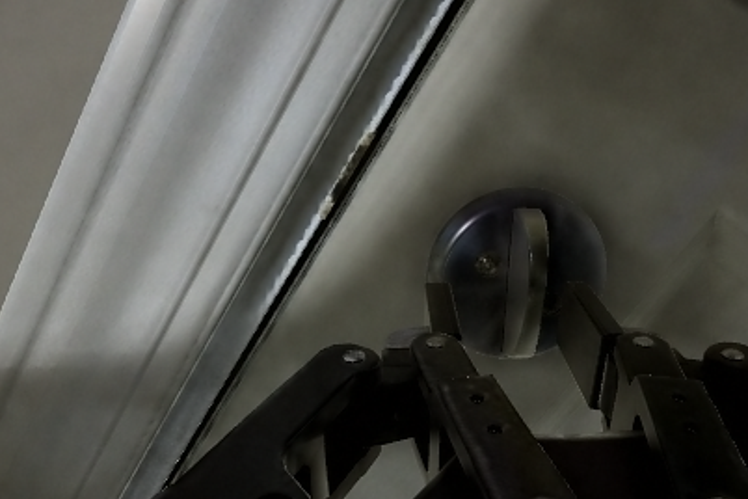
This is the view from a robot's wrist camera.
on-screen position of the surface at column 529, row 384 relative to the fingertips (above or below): Below
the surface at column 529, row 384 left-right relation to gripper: Right
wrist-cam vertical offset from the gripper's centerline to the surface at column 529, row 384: 4.1 cm down
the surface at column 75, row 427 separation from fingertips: 15.0 cm
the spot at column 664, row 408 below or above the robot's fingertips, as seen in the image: Below
